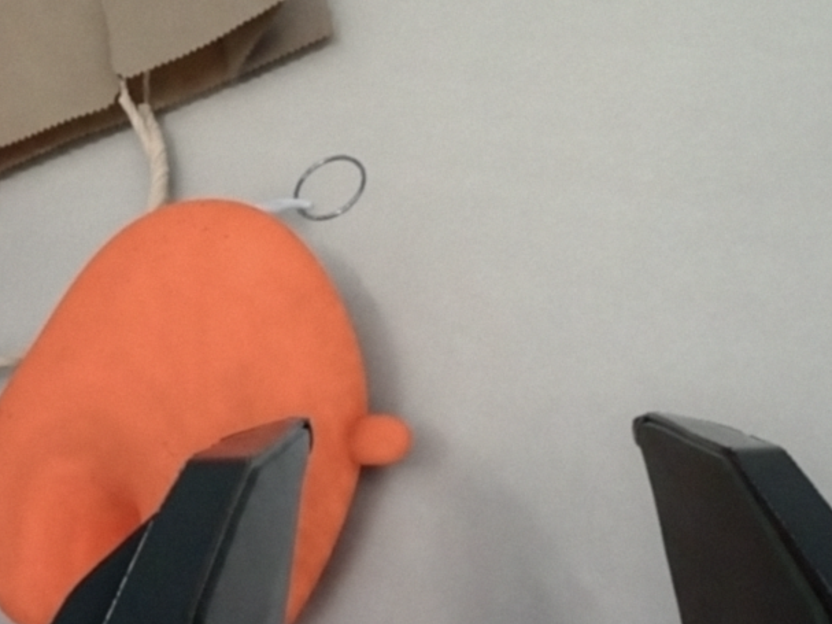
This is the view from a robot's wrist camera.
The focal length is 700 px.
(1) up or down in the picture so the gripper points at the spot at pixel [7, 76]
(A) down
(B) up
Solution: B
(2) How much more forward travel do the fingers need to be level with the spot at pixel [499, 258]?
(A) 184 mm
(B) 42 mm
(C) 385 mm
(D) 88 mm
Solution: D
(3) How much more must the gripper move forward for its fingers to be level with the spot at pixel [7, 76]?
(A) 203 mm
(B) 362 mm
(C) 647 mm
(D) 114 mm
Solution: A
